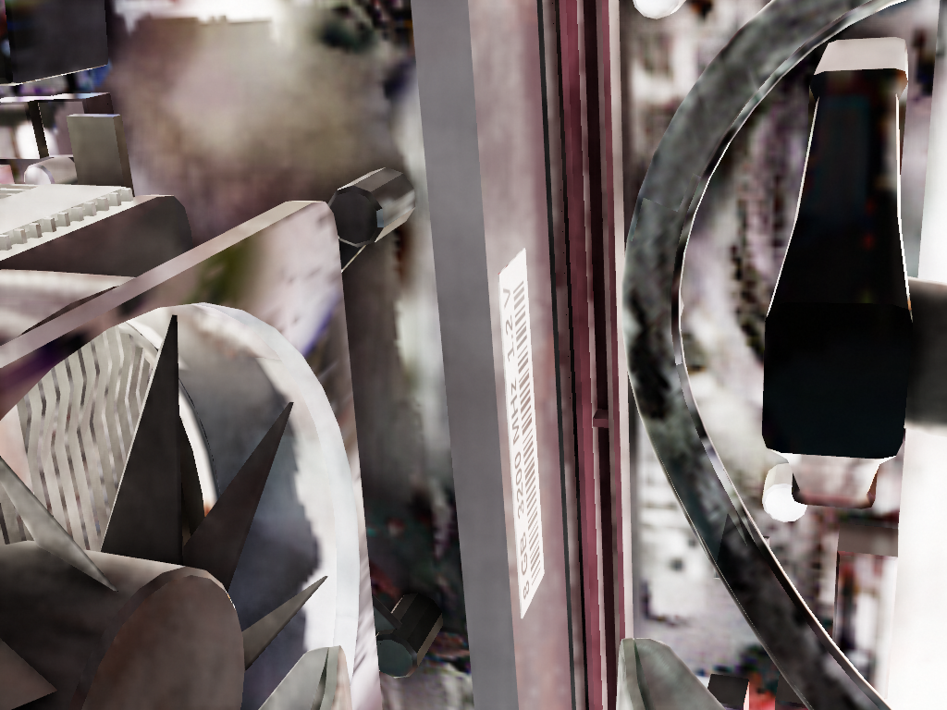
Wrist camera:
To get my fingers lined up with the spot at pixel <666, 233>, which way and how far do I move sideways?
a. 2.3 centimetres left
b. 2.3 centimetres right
b. 2.3 centimetres right
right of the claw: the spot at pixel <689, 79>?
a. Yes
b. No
a. Yes
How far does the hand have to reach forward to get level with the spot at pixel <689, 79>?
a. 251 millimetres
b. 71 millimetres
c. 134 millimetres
b. 71 millimetres
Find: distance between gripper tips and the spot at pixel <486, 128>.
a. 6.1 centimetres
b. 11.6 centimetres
a. 6.1 centimetres
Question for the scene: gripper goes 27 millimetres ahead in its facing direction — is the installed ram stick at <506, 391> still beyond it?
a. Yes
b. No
a. Yes
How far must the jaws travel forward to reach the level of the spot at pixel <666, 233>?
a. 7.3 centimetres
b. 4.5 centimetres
b. 4.5 centimetres
